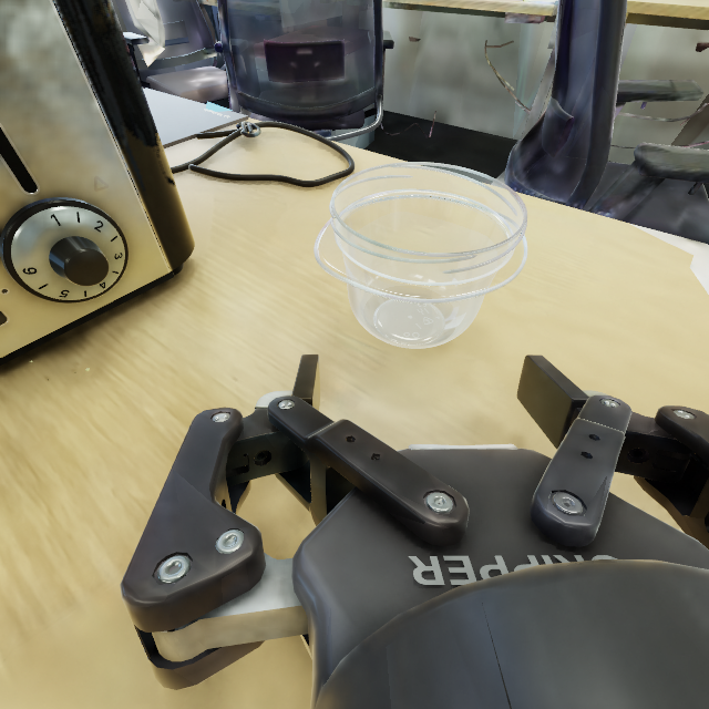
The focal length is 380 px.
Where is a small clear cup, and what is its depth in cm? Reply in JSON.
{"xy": [391, 260], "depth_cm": 14.7}
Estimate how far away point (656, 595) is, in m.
0.038
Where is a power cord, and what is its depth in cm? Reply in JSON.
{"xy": [238, 133], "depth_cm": 40.4}
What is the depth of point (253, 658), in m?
0.119
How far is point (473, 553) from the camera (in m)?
0.072
